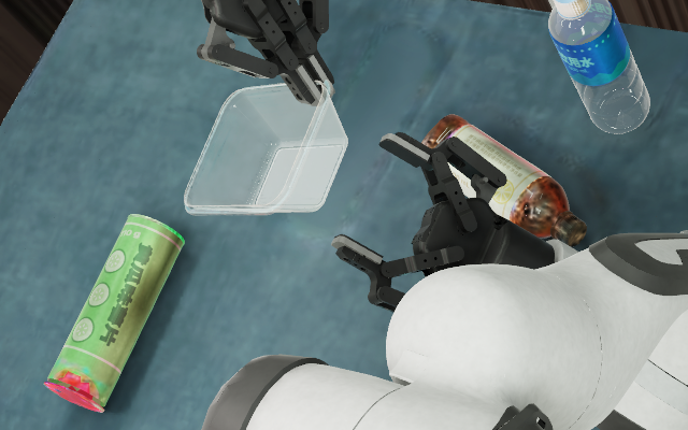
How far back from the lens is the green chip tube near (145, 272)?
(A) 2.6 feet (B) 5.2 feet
B
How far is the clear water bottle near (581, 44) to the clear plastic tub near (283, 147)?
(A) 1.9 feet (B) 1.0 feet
B
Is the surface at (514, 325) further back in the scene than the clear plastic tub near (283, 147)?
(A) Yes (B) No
B
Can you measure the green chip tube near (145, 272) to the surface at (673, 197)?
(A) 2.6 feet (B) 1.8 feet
B
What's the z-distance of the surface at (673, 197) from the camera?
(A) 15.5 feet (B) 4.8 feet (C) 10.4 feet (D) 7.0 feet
B
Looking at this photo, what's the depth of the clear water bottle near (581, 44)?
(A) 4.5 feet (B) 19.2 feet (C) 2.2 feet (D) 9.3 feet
A
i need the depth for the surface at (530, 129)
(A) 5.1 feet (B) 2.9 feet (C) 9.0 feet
A
